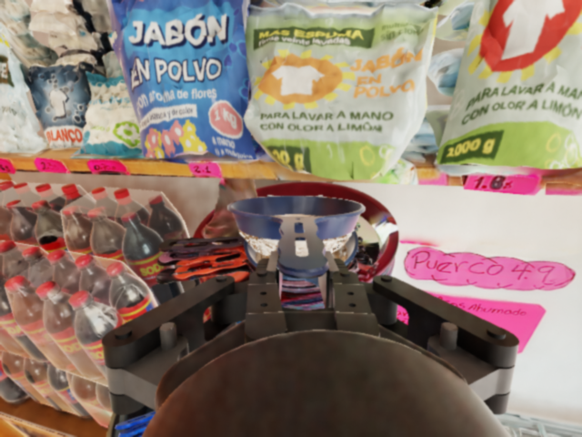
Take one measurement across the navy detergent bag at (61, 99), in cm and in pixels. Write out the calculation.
Physical size ≈ 13.2 cm
Endpoints: (61, 63), (61, 148)
Size in the image = 148 − 63 = 85 px
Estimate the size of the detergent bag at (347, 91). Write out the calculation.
Physical size ≈ 15.9 cm
Endpoints: (251, 90), (426, 92)
Size in the image = √((426 − 251)² + (92 − 90)²) = 175 px
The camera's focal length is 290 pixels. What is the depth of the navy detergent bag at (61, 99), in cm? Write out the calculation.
Distance from the camera = focal length × physical size ÷ size in the image = 290 × 13.2 ÷ 85 = 45.0 cm
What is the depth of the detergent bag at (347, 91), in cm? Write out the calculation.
Distance from the camera = focal length × physical size ÷ size in the image = 290 × 15.9 ÷ 175 = 26.3 cm
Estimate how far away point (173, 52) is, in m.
0.31
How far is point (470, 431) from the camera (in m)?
0.04
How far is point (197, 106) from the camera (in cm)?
32.2
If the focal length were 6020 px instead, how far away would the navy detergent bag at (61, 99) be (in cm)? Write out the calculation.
Distance from the camera = focal length × physical size ÷ size in the image = 6020 × 13.2 ÷ 85 = 934.9 cm
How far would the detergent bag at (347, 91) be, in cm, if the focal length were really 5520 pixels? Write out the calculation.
Distance from the camera = focal length × physical size ÷ size in the image = 5520 × 15.9 ÷ 175 = 501.5 cm
